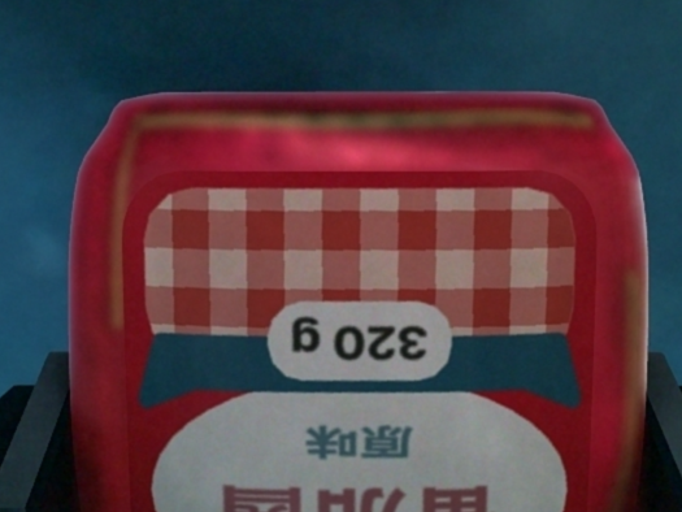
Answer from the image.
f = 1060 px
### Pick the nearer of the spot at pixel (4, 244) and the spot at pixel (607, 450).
The spot at pixel (607, 450).

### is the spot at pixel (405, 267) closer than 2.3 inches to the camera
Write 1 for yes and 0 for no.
0

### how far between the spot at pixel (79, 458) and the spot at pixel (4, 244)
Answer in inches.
~5.0 inches.

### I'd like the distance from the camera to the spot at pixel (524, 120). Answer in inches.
~5.1 inches.

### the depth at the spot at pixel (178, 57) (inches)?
~8.8 inches.

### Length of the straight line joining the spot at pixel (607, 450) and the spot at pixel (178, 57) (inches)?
~5.1 inches.

